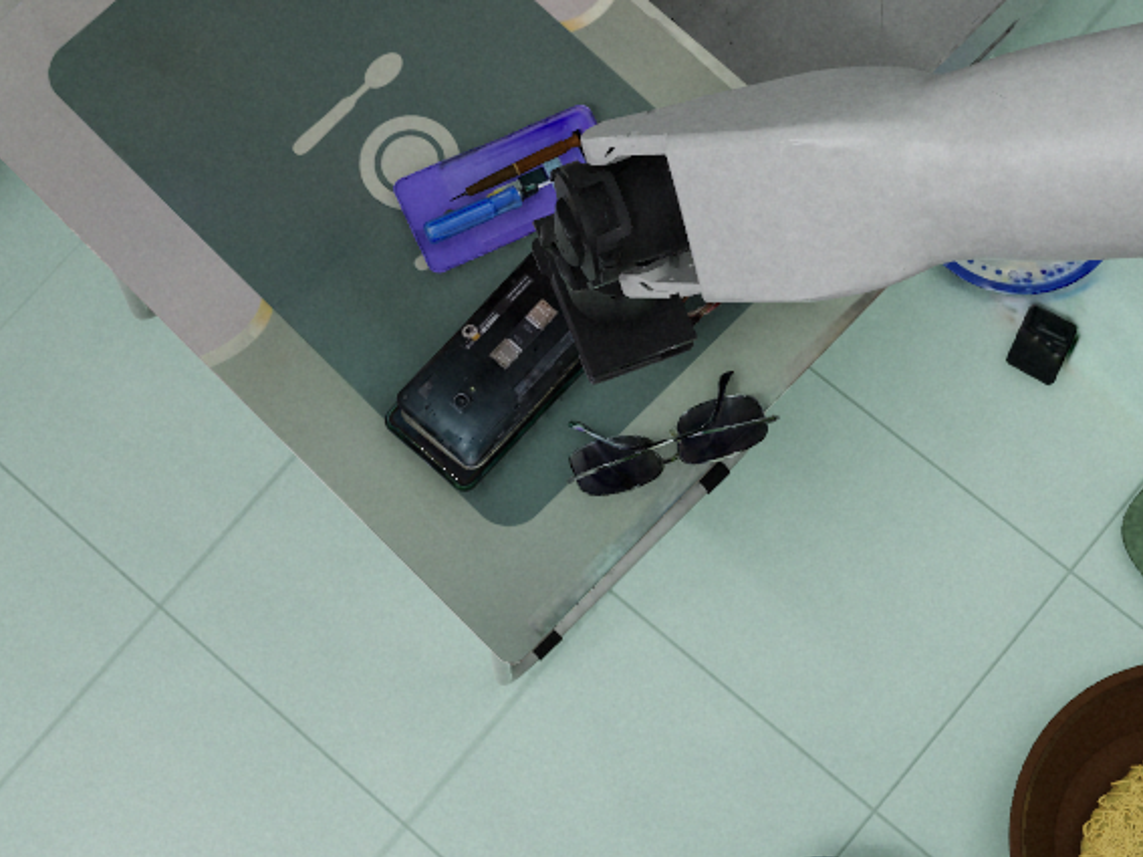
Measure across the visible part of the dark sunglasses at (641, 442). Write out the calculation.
Real size ~ 13.2 cm
Edges: (570, 465), (759, 405)
Size in the image = sqrt((759 - 570)**2 + (465 - 405)**2) = 198 px
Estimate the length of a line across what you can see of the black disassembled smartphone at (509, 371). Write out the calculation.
Real size ~ 7.2 cm
Edges: (461, 327), (540, 400)
Size in the image = sqrt((540 - 461)**2 + (400 - 327)**2) = 108 px
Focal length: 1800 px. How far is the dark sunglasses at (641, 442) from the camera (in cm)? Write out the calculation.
Distance = focal length * real size / size in the image = 1800 * 13.2 / 198 = 120.0 cm
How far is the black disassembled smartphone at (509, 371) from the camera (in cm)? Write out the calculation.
Distance = focal length * real size / size in the image = 1800 * 7.2 / 108 = 120.0 cm
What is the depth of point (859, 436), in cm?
175.4
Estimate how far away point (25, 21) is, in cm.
130.0
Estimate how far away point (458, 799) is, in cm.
170.4
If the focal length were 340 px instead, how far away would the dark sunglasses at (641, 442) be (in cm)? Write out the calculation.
Distance = focal length * real size / size in the image = 340 * 13.2 / 198 = 22.7 cm
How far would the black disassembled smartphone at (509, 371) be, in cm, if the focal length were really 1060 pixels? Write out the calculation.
Distance = focal length * real size / size in the image = 1060 * 7.2 / 108 = 70.7 cm
